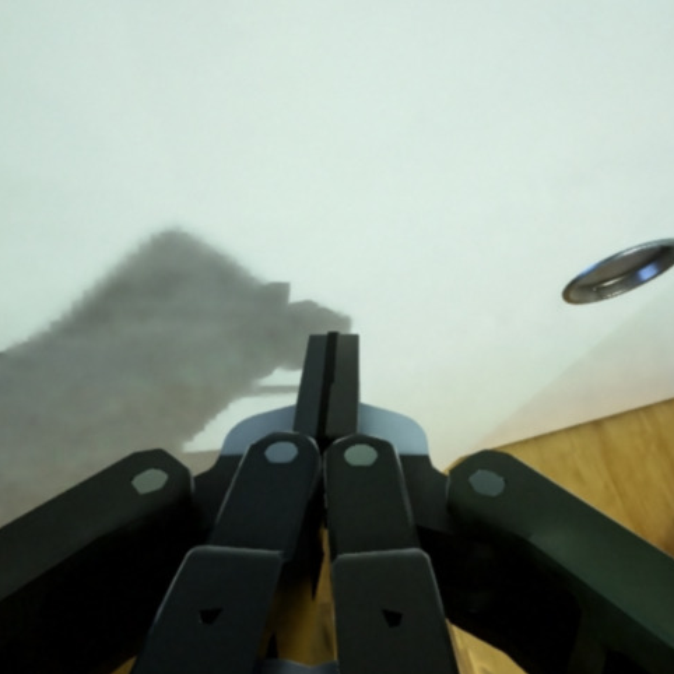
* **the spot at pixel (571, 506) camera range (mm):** 80
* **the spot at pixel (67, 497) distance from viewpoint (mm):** 85
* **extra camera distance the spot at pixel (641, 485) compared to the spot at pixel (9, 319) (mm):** 987
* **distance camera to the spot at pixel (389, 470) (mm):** 87
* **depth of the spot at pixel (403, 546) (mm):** 75
